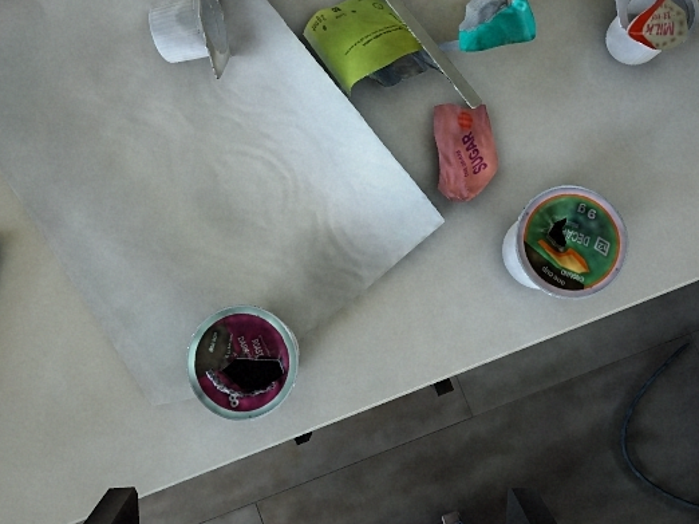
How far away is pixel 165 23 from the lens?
0.28m

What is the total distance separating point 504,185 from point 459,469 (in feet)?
3.13

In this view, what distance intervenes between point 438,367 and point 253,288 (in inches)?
4.13

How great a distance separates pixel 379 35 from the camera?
0.29 m

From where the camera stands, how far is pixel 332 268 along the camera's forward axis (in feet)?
0.98

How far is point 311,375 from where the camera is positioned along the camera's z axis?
29.8 cm

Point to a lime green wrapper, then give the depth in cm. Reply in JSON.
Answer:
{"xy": [352, 36], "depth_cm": 29.5}

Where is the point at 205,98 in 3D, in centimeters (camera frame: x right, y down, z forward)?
(-7.8, -8.8, 30.8)

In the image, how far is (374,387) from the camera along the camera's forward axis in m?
0.30

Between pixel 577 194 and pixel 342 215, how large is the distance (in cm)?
11.4

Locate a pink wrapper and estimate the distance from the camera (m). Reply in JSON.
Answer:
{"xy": [462, 126], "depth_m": 0.299}

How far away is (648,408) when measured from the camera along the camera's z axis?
44.78 inches

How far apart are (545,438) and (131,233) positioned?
103.8 cm

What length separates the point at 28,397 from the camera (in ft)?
0.98

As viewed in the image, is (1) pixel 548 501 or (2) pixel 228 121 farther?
(1) pixel 548 501

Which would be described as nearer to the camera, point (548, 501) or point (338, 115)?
point (338, 115)

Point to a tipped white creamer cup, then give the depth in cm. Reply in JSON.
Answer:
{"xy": [198, 14], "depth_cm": 27.1}

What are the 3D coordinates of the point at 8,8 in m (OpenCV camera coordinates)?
(-0.190, -0.141, 0.315)

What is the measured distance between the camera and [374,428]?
114.4cm

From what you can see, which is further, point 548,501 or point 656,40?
point 548,501
